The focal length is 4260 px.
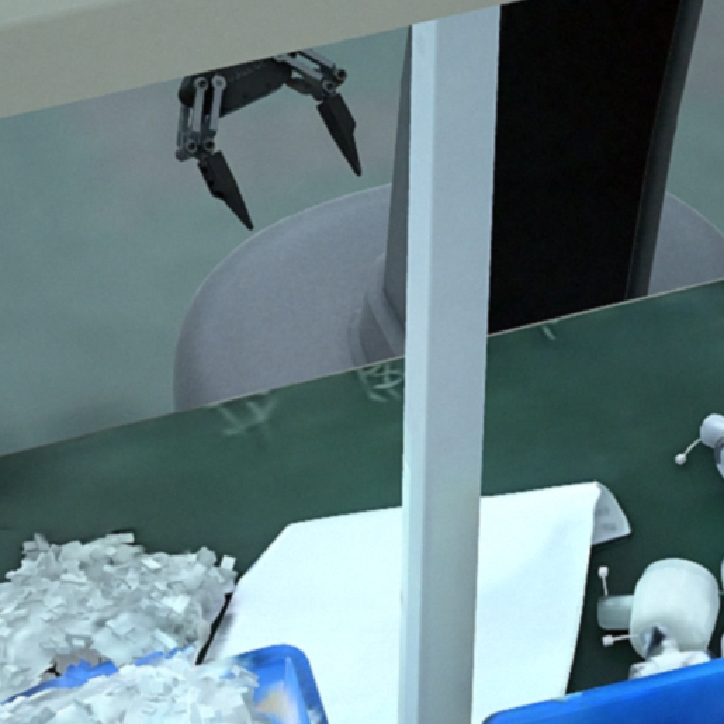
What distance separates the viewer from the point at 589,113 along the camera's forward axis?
3.48 m

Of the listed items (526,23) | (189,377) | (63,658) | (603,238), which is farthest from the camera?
(189,377)

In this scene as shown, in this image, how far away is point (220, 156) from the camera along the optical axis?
301.5cm

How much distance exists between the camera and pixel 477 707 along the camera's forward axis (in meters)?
2.93

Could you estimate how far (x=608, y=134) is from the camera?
11.516ft

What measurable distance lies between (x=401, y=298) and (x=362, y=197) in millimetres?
286

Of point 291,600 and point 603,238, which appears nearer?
point 291,600

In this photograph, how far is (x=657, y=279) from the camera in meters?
3.91

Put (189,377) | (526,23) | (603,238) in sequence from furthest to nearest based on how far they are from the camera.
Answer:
(189,377) > (603,238) > (526,23)

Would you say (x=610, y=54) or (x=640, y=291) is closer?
(x=610, y=54)

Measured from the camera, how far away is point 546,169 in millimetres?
3521

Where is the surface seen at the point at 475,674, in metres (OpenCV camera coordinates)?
(0.079, 0.216, 2.954)

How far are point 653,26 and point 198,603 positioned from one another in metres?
0.71

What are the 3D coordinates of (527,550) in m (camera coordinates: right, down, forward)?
(0.118, 0.134, 3.029)

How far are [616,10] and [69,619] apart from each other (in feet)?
2.45

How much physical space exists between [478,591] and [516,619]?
0.121 feet

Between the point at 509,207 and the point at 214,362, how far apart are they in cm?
41.6

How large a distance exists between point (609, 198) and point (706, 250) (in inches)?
14.89

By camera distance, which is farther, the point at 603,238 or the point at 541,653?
the point at 603,238

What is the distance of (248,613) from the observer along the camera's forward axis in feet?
9.81

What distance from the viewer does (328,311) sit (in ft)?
12.70

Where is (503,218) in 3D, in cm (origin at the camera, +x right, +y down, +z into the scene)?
(11.8, -12.0, 355.4)

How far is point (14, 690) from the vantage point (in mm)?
2895
